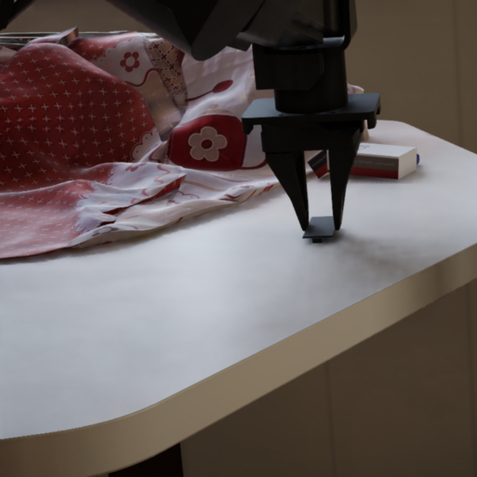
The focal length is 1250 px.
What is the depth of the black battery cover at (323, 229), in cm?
100.8
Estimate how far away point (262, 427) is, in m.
2.137
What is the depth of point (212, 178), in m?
1.232
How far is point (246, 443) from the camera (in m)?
2.137
